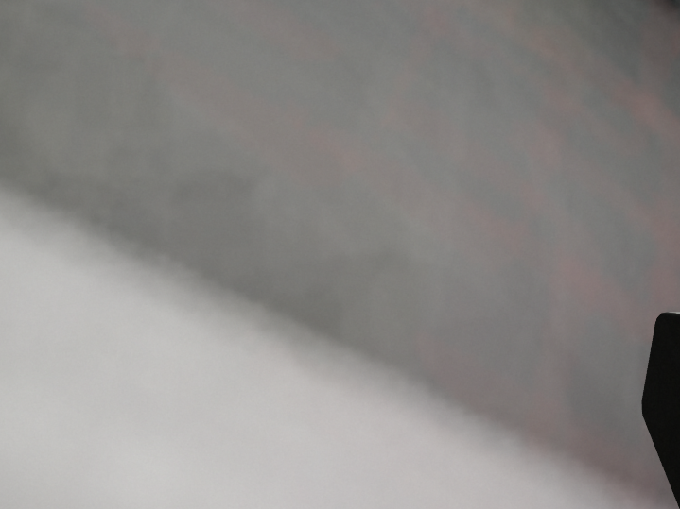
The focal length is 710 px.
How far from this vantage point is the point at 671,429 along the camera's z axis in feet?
0.271

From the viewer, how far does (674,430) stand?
0.082 meters

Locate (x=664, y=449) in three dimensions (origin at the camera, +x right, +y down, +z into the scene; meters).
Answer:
(0.039, 0.023, 0.084)

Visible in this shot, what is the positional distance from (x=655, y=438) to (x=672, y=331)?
0.014 m

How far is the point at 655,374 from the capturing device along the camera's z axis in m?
0.087

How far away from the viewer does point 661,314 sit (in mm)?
85

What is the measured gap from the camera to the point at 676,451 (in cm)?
8.1

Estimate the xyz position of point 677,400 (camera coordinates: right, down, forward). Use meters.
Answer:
(0.039, 0.017, 0.081)

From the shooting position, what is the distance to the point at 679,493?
8.1 cm

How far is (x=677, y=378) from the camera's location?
0.267ft

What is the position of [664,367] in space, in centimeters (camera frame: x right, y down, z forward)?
(3.9, 1.4, 8.4)

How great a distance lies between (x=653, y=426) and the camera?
8.7 cm

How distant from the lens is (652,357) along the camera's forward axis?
88 mm
